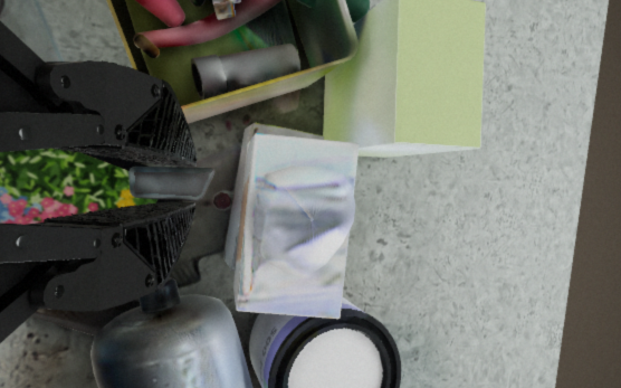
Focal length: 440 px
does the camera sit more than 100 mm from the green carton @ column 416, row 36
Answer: yes
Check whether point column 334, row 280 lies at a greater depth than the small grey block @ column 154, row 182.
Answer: yes
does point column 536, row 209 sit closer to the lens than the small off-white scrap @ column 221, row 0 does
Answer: no
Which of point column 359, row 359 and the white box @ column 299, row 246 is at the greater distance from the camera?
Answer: point column 359, row 359
